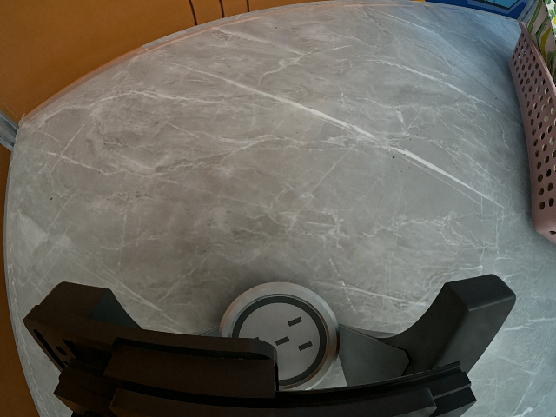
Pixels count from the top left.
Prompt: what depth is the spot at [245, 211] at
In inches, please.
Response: It's 7.3 inches away.

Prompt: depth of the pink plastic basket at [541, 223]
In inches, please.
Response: Maybe 6.4 inches.

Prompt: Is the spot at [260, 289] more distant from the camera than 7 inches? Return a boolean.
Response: false

